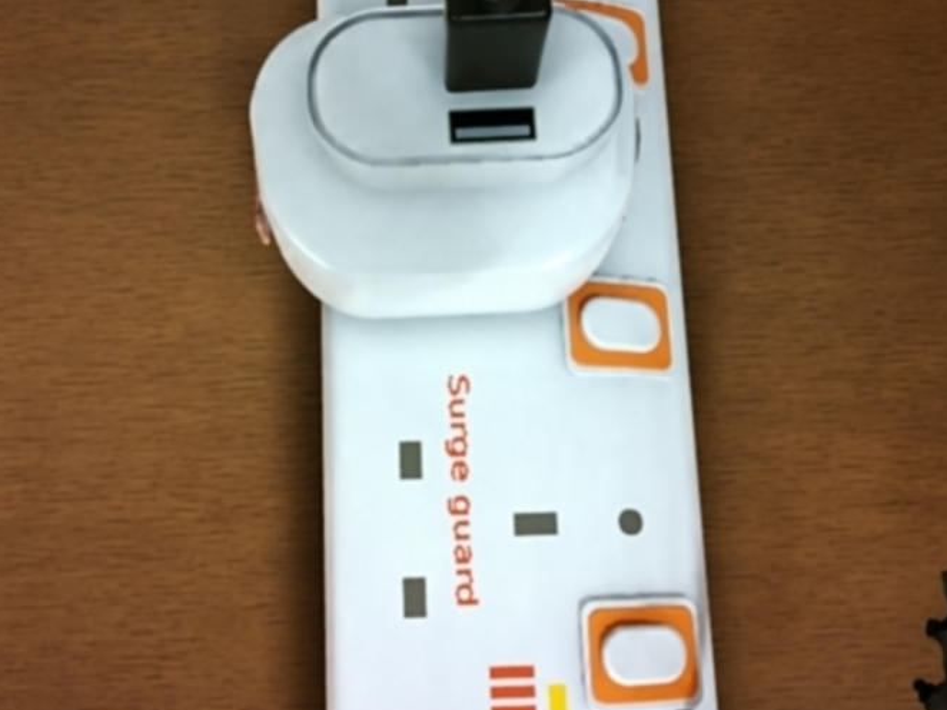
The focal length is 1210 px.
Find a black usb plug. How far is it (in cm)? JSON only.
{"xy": [474, 40], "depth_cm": 16.3}
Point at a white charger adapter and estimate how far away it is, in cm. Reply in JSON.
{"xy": [395, 231], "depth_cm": 18.2}
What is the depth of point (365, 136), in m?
0.180
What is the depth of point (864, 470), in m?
0.229
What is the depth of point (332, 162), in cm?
18.3
